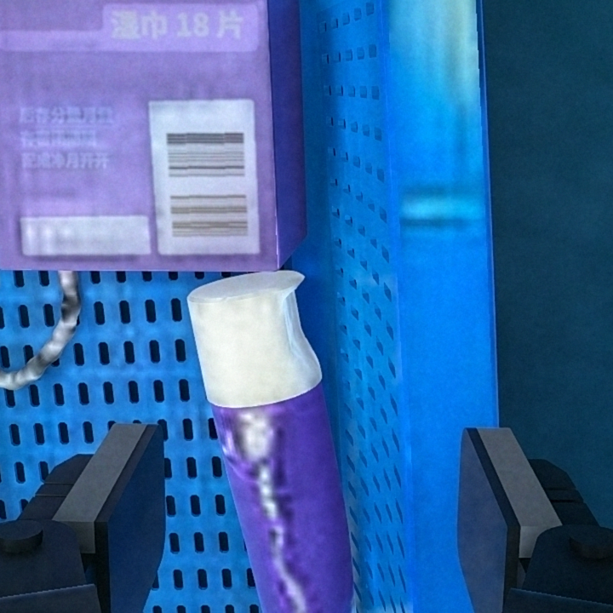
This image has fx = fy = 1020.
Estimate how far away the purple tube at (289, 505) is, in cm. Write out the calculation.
Physical size ≈ 2.9 cm
Endpoints: (238, 516), (342, 495)
Size in the image = √((342 - 238)² + (516 - 495)²) = 106 px
Distance from the camera = focal length · physical size / size in the image = 1020 · 2.9 / 106 = 27.9 cm
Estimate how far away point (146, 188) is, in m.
0.234
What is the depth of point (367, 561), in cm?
26.6
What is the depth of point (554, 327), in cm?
28.5
